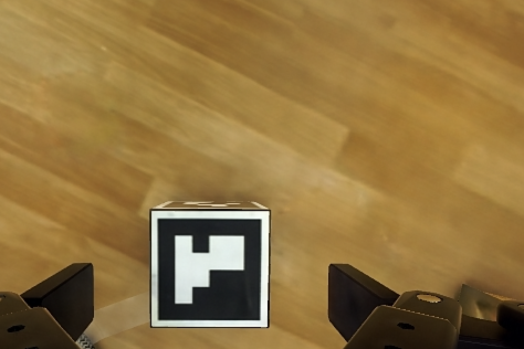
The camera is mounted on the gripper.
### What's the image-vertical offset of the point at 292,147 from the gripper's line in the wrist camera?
up 6.1 cm

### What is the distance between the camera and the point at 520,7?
19.8 cm

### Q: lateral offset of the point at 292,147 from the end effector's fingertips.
right 5.0 cm

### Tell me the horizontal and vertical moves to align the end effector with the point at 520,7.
right 19.1 cm, then up 14.8 cm

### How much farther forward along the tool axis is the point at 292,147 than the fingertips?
7.4 cm

